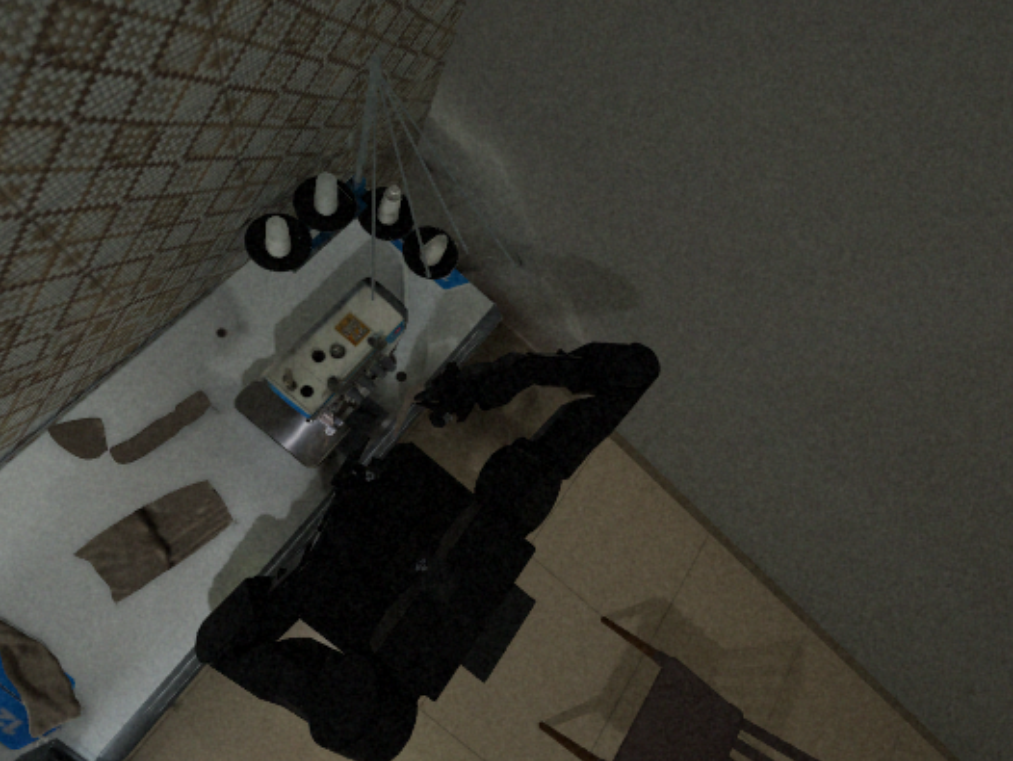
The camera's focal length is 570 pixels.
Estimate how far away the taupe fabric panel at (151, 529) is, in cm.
114.0
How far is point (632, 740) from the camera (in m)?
1.692
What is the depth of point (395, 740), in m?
0.808
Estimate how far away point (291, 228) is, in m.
1.207
